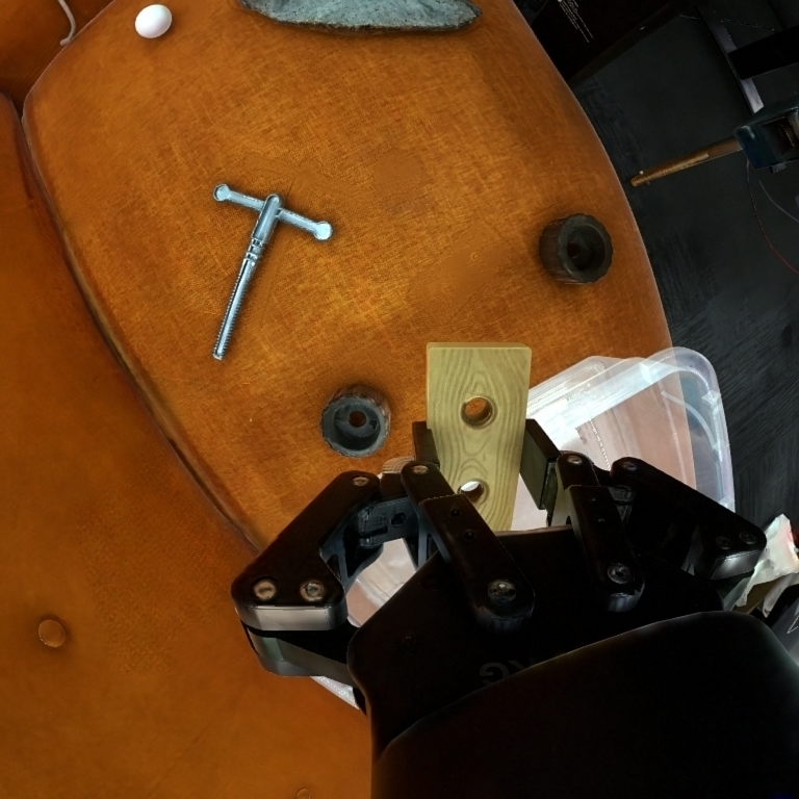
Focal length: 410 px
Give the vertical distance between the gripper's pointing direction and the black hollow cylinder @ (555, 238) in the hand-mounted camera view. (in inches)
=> 3.8 inches up
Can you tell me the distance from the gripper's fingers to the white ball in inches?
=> 17.4 inches
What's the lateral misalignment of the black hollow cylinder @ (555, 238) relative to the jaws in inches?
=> 3.8 inches right
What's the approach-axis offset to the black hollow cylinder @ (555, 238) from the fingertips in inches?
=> 6.5 inches
